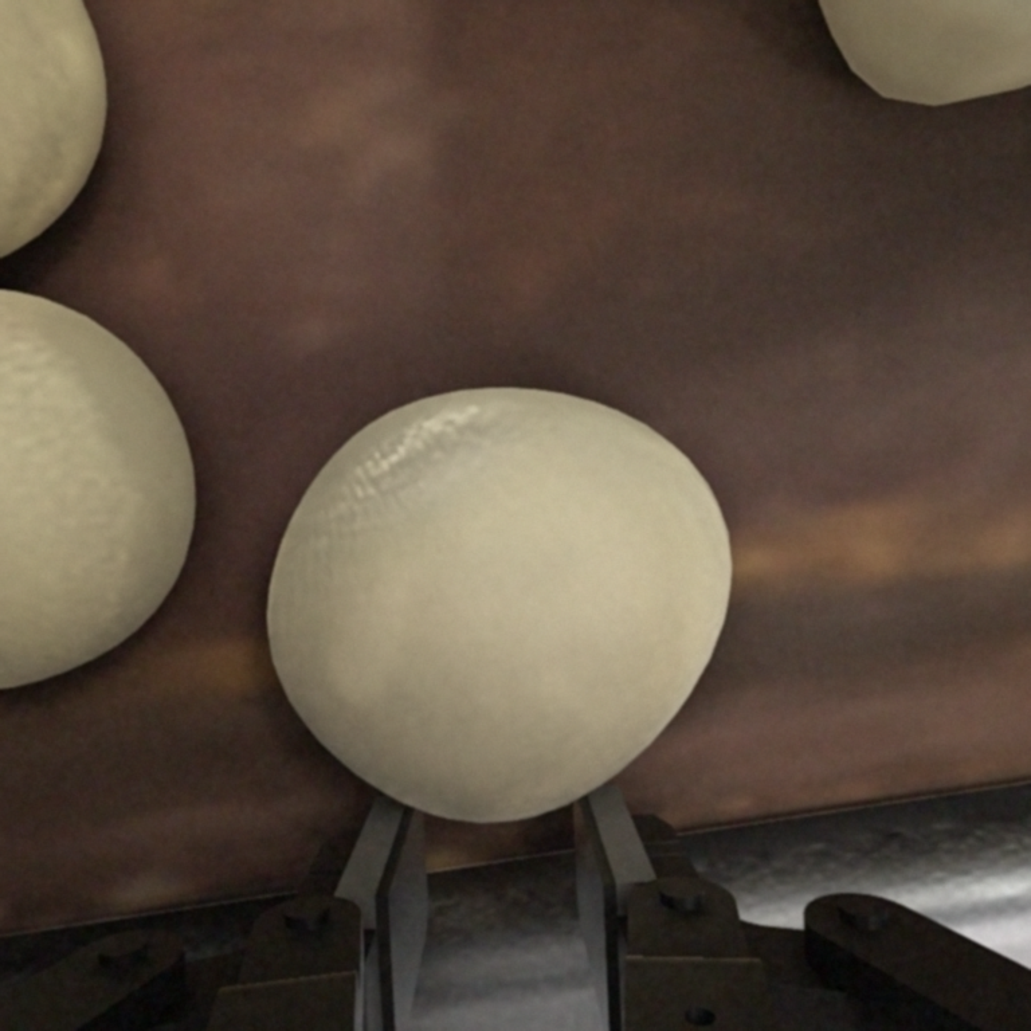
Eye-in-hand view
Prompt: The cream dough ball at (573,538) less wide than 3 cm?
Response: Nope.

Prompt: So how far away from us is the cream dough ball at (573,538) in this picture? A rough figure will do. Answer in a sentence.
Response: I'd say 12 cm.

